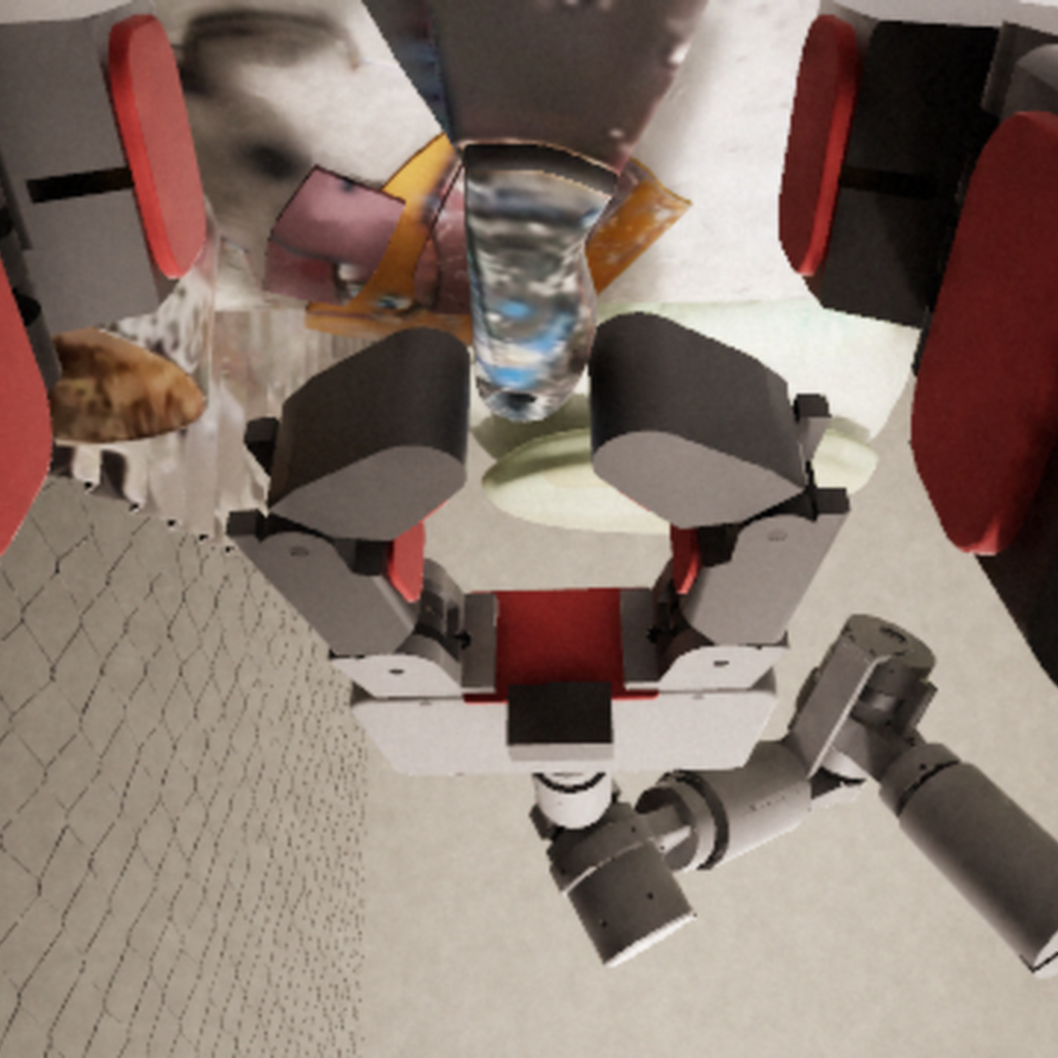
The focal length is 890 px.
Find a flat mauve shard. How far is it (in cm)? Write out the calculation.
Location: (336, 224)
Edges: (276, 221), (378, 262)
Size in the image = √((378 − 276)² + (262 − 221)²) = 110 px
Physical size ≈ 4.6 cm
Distance = focal length × physical size ÷ size in the image = 890 × 4.6 ÷ 110 = 37.2 cm
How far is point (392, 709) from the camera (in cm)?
36.6
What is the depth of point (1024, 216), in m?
0.070
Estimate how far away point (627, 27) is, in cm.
12.8
